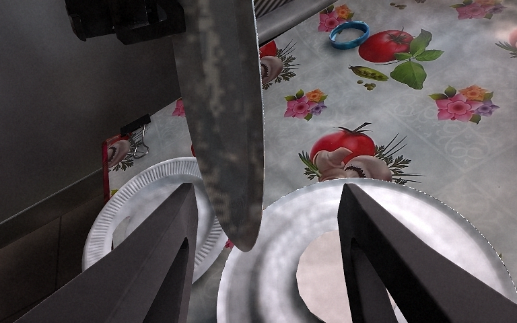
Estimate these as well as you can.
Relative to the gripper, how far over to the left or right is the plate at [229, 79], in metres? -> The side-to-side move that centers the gripper on the plate at [229, 79] is 0.016 m left.
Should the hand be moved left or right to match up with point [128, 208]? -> Aligning the TCP with point [128, 208] requires a shift to the left.
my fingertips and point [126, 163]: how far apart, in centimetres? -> The gap between the jaw tips and point [126, 163] is about 42.3 cm.
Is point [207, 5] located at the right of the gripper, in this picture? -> no
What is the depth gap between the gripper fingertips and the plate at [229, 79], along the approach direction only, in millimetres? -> The along-axis distance from the fingertips to the plate at [229, 79] works out to 72 mm.
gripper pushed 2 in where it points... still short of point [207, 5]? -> yes
